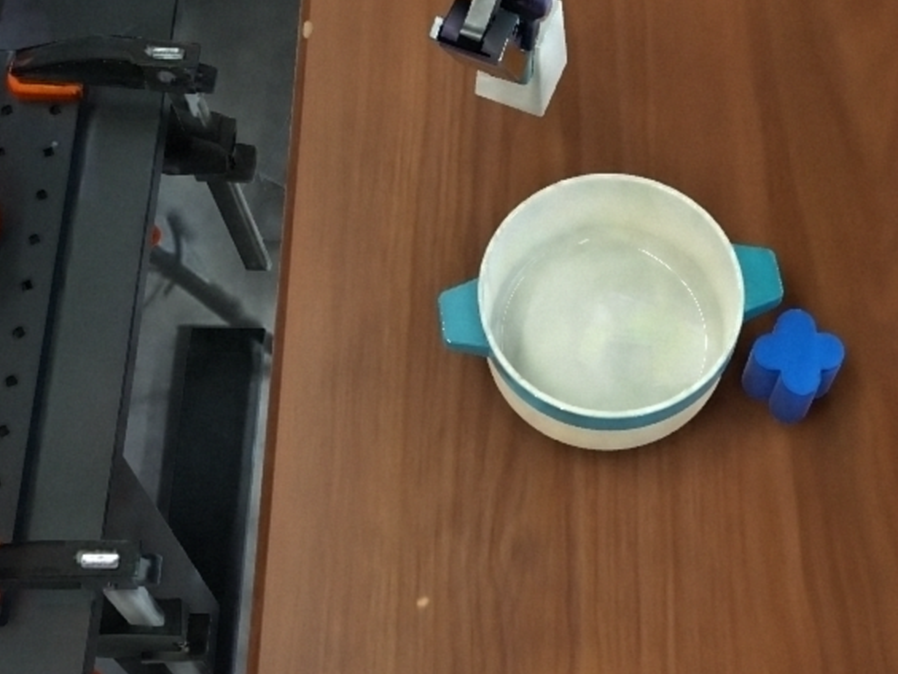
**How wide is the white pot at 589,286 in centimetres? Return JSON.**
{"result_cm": 12.9}

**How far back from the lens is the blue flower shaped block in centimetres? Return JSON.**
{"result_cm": 79.1}

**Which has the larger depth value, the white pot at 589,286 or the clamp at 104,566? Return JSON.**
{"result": "white pot"}

